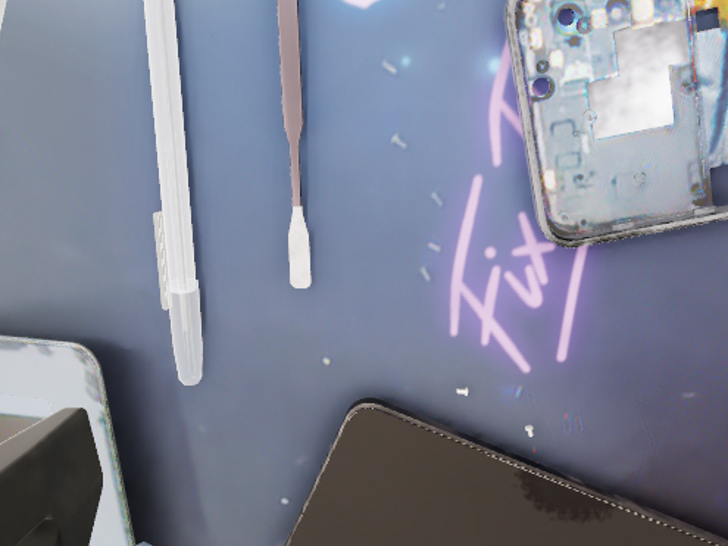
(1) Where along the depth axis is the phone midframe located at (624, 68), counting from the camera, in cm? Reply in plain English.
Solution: The depth is 23 cm.
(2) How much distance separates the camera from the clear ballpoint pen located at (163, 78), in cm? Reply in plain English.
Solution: 23 cm from the camera.
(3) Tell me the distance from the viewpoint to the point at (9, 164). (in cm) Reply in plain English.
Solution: Estimated at 25 cm.
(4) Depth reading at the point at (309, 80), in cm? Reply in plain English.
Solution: Approximately 24 cm.
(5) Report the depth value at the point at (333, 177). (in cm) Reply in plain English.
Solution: That's 25 cm.
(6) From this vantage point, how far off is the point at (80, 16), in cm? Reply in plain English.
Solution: I'd say 24 cm.
